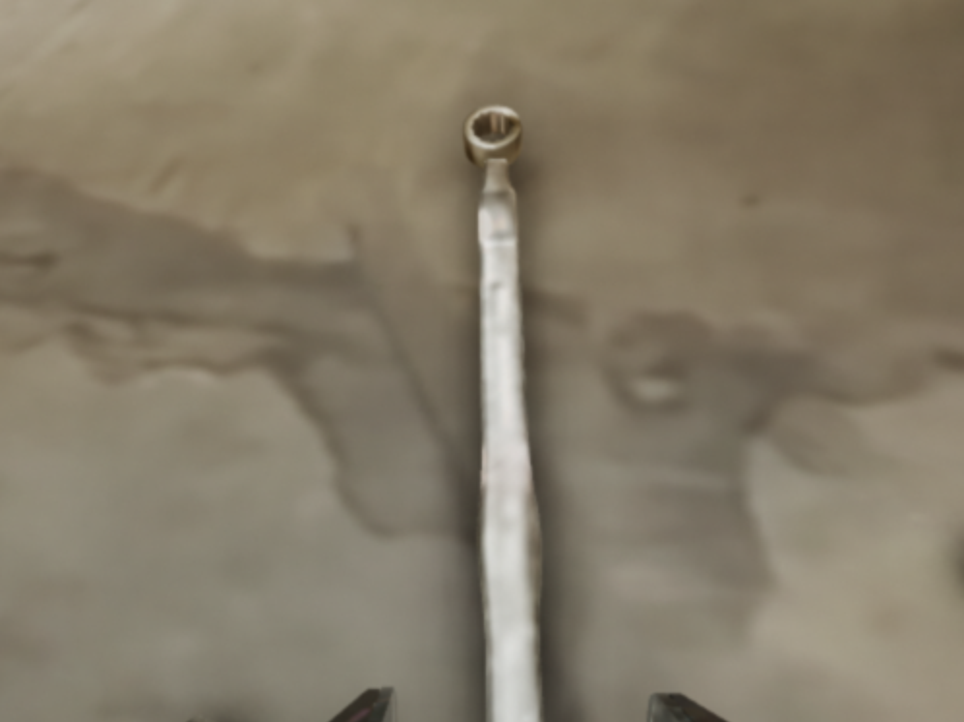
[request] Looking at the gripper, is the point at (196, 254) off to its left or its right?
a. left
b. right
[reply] a
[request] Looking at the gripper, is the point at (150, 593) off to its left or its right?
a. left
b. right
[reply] a
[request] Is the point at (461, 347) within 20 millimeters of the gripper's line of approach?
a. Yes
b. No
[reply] b
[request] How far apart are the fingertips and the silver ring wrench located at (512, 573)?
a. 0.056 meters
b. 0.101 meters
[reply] a
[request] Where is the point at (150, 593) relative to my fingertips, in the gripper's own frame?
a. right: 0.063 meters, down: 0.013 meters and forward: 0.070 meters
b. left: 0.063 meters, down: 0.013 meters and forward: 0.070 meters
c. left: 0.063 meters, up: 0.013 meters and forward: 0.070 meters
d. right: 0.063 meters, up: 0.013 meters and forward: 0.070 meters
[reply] b
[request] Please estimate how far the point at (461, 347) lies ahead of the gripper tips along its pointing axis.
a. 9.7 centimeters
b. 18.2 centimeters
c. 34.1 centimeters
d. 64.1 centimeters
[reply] a
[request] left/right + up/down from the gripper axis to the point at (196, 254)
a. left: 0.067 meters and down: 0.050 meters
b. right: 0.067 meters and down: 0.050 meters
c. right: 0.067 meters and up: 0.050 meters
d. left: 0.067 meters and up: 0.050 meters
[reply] d
